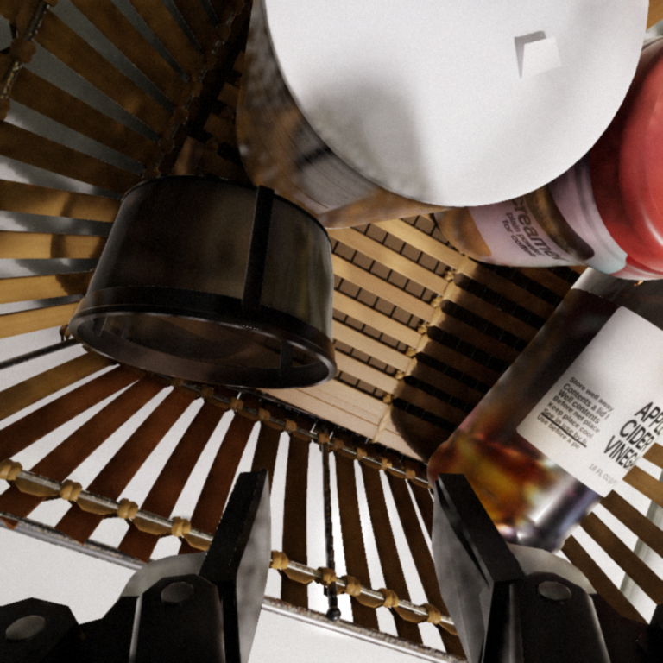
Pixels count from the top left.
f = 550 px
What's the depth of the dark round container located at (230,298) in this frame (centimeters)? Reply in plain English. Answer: It's about 16 cm away.
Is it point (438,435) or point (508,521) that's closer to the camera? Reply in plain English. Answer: Going with point (508,521).
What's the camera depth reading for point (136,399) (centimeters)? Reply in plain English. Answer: Looks like 22 cm.
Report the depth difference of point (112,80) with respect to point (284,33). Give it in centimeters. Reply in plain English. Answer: Point (112,80) is farther by 8 cm.
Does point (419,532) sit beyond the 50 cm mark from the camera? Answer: No.
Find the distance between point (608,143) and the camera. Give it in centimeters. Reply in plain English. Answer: About 14 cm from the camera.
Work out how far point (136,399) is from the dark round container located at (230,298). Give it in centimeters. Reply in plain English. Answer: About 9 cm apart.
